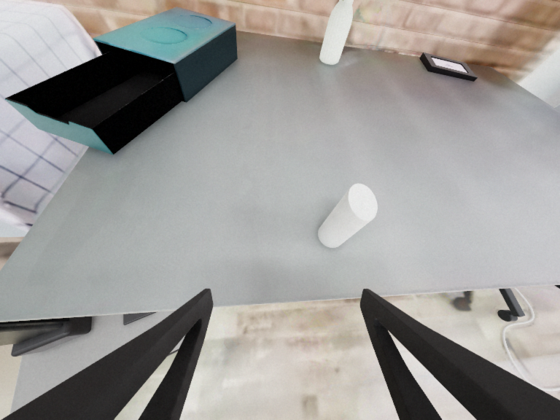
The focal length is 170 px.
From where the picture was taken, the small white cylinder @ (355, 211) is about 15.2cm away.
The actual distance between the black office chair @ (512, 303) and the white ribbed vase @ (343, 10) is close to 151.4cm.
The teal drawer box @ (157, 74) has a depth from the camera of 37.5cm.
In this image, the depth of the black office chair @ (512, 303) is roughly 89.6cm.
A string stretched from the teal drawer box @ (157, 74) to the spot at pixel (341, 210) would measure 48.7cm.
